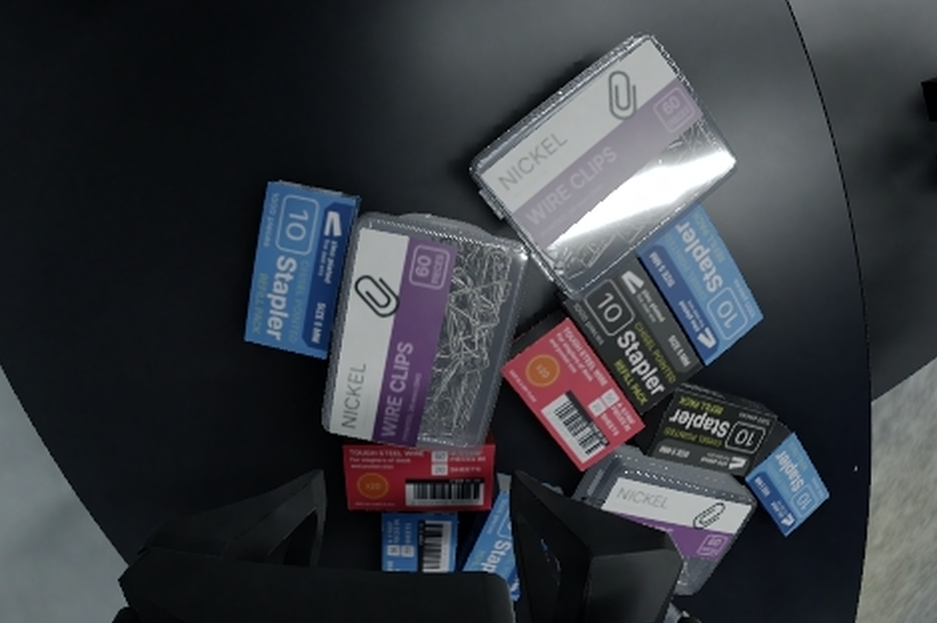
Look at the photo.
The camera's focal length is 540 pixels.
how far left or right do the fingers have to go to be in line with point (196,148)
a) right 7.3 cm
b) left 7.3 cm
b
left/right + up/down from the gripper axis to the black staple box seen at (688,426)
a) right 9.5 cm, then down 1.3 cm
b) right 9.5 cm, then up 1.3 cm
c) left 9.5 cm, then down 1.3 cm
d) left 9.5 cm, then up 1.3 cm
b
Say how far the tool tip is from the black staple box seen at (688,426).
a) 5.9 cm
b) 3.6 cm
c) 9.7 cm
c
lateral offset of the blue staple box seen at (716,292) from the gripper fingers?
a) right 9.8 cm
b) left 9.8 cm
a
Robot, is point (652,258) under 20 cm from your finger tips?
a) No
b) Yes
b
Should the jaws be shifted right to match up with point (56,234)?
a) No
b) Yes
a
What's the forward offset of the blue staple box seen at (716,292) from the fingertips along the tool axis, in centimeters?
1.2 cm.
